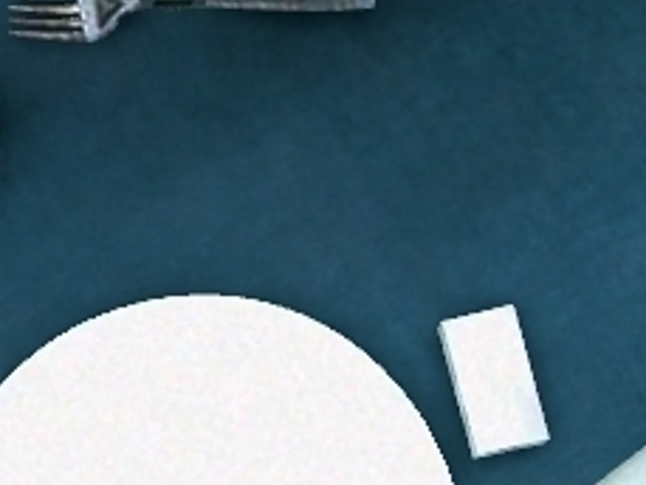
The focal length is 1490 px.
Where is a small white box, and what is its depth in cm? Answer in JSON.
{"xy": [466, 339], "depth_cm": 61.7}
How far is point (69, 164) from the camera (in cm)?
65.1
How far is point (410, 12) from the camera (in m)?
0.675
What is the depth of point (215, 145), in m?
0.654
